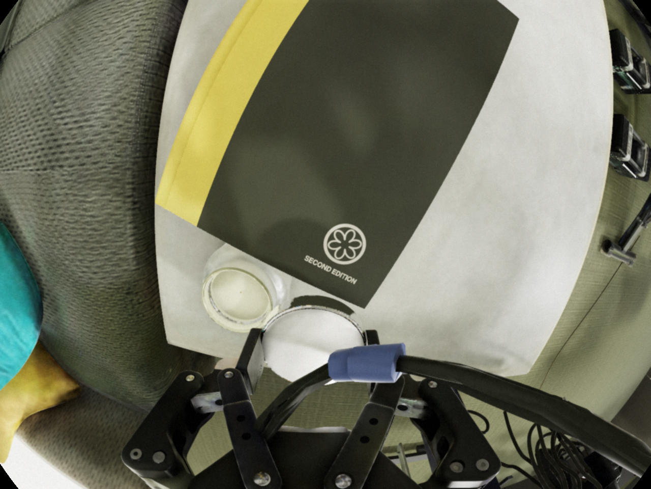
Q1. The black book near [383, 93], relative to the gripper: left side or right side?
A1. Measured against the claw, the black book near [383, 93] lies right.

